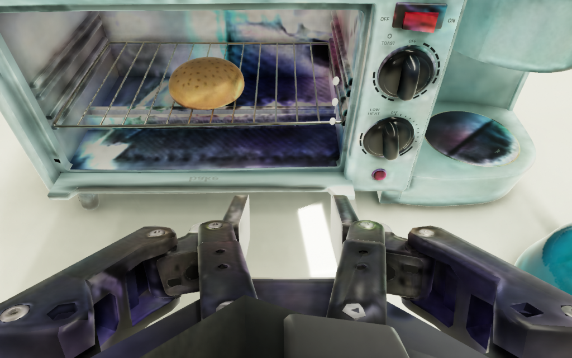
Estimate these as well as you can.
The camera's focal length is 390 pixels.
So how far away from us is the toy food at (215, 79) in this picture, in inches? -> 12.8
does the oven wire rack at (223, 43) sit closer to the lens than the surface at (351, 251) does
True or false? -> false
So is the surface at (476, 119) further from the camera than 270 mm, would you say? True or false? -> true
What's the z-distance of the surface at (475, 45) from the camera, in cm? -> 28.3
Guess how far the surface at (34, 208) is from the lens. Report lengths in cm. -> 36.9
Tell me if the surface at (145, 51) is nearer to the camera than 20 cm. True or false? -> false
